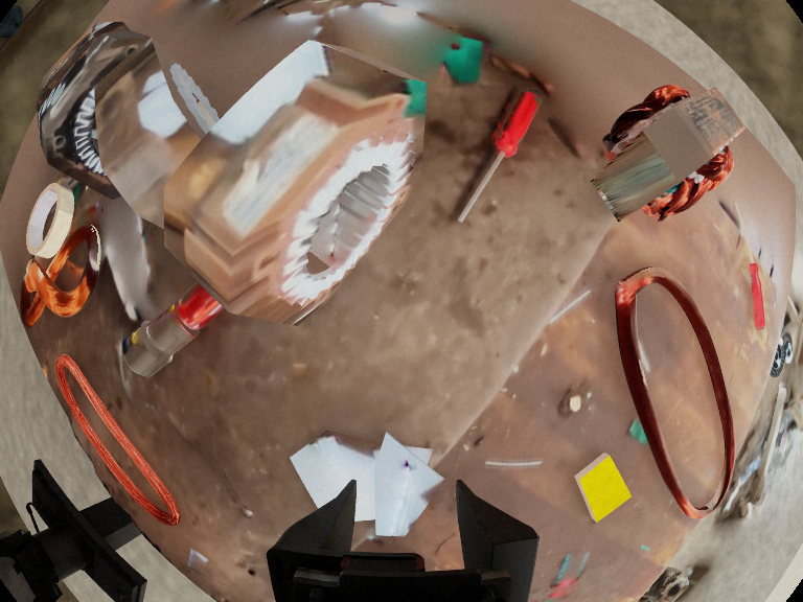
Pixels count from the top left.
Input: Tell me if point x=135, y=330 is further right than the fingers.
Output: No
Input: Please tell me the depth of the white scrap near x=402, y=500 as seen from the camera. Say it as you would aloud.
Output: Twenty-one centimetres
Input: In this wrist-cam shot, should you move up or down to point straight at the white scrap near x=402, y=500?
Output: Down
